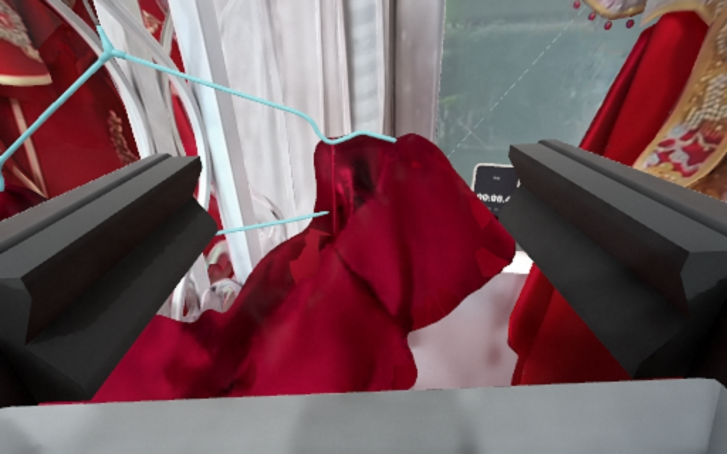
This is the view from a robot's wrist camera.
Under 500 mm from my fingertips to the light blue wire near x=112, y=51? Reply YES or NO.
YES
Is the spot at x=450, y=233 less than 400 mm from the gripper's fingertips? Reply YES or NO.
YES
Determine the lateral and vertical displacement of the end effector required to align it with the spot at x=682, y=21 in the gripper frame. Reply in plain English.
To point right at the spot at x=682, y=21, I need to shift 266 mm right and 54 mm up.
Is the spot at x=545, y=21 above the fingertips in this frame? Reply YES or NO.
YES.
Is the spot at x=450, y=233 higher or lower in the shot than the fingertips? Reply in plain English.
The spot at x=450, y=233 is lower in the shot.
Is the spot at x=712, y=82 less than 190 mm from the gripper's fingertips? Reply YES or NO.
NO
